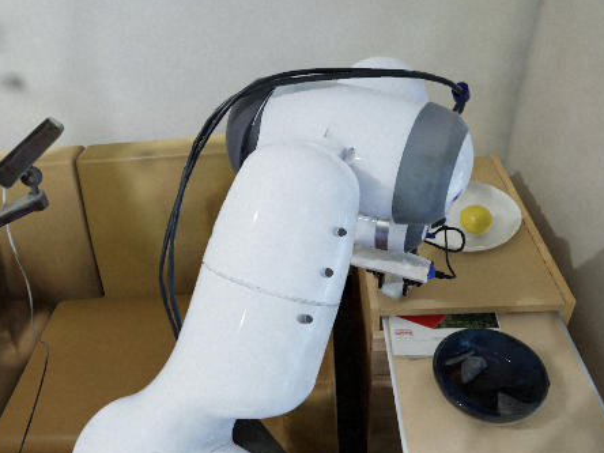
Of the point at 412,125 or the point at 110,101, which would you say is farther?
the point at 110,101

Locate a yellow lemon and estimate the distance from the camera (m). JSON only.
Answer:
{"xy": [476, 222], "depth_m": 1.205}

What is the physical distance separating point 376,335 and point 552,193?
629 millimetres

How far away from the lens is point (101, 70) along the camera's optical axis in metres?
1.514

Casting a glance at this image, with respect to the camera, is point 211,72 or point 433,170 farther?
point 211,72

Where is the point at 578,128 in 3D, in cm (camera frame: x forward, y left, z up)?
(125.2, -61.7, 21.9)

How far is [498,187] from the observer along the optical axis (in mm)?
1393

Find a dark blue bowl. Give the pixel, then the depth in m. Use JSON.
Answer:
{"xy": [470, 338], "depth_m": 1.022}

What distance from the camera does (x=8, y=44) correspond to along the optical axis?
1458 millimetres

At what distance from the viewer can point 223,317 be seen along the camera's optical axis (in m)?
0.357

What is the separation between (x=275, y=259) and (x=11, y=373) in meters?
1.337

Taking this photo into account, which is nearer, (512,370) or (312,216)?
(312,216)

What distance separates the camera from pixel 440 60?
1.524m

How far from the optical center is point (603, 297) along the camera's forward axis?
1181mm

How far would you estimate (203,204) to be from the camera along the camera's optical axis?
4.728 feet

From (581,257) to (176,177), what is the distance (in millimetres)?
1012

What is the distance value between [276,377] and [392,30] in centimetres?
130.3

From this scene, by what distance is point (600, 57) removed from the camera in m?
1.149

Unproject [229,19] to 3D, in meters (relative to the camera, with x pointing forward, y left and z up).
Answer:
(1.435, 0.202, 0.567)
